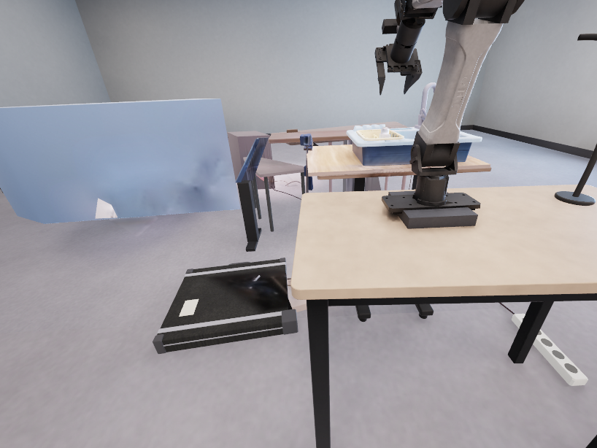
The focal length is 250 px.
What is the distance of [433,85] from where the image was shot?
2.841 ft

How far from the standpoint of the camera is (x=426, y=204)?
1.695 feet

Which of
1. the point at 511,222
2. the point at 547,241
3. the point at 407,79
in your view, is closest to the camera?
the point at 547,241

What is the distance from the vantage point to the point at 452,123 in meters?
0.434

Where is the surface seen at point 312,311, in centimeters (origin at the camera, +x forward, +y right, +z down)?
(42.7, 2.5, 14.4)

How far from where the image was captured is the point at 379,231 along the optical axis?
505 mm

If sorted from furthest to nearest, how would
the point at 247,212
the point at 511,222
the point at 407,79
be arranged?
the point at 247,212 → the point at 407,79 → the point at 511,222

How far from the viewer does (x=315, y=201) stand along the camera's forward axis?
2.160 ft

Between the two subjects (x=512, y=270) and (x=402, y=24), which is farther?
(x=402, y=24)

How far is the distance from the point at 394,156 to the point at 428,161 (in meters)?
0.307

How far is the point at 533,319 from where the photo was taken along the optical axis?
80.0cm

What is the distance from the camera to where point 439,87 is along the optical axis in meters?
0.418

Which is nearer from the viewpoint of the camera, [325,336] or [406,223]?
[325,336]

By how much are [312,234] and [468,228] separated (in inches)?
12.58

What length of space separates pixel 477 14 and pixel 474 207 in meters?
0.349

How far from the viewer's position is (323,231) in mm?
520

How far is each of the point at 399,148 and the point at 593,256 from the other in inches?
19.95

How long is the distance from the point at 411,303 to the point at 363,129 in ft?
2.365

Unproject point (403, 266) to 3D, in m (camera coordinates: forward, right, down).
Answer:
(0.407, 0.176, 0.070)

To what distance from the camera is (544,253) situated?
0.406 meters

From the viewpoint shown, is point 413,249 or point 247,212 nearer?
point 413,249

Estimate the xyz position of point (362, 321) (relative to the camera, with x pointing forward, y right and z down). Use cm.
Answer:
(111.8, 28.8, 42.6)

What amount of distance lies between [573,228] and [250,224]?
1457 mm
